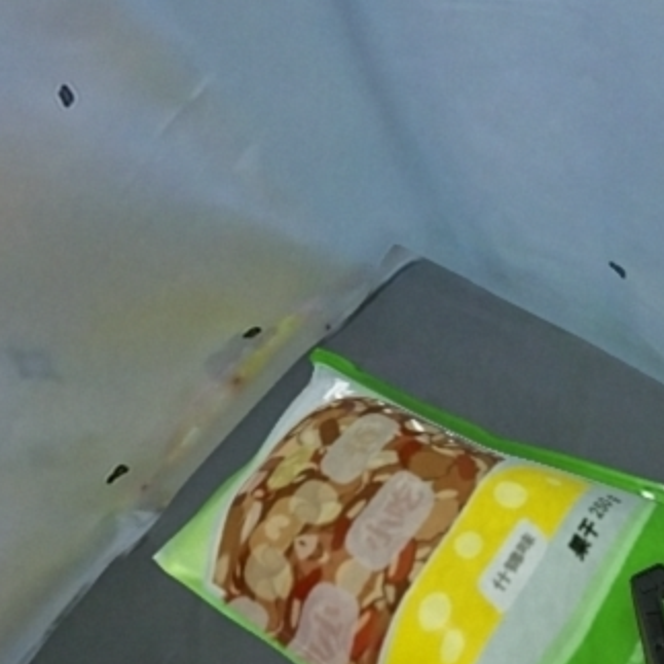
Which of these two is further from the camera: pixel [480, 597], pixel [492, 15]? Pixel [492, 15].
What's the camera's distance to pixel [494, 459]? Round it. 26 centimeters.
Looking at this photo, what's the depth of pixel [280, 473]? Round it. 28 centimeters.
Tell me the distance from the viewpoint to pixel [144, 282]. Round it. 43 centimeters.
